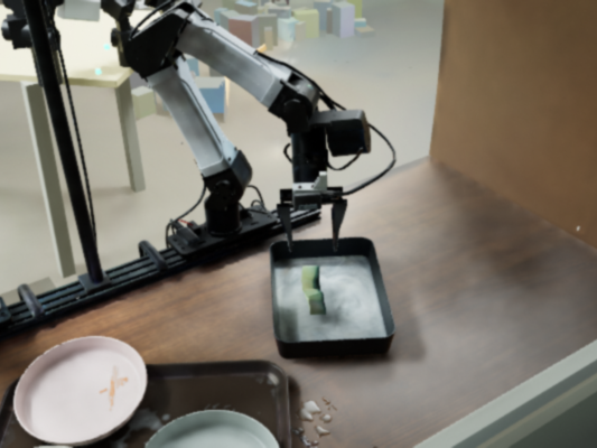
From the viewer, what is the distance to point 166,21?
1097 millimetres

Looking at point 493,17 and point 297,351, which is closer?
point 297,351

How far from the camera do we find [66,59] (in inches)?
88.48

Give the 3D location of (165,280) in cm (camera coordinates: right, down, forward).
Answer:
(-23.4, 9.9, 128.0)

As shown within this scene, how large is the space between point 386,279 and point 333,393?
0.286m

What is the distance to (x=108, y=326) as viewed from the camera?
1.180 meters

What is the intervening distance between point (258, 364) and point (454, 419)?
0.948 feet

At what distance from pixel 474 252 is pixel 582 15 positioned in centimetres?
43.9

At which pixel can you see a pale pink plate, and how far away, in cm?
[96,391], 103.9 cm

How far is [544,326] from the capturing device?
116.5 cm

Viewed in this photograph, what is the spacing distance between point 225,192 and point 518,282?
0.523 metres

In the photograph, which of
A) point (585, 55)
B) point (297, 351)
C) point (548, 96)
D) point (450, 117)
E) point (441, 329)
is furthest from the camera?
point (450, 117)

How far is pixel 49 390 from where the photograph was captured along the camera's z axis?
3.418ft

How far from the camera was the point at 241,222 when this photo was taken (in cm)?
134.4

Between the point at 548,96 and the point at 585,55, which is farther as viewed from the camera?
the point at 548,96

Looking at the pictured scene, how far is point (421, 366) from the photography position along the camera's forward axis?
109.3 centimetres

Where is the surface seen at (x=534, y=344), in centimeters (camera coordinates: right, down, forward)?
(36.2, 18.4, 113.1)

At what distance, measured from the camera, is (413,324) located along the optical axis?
117.3cm
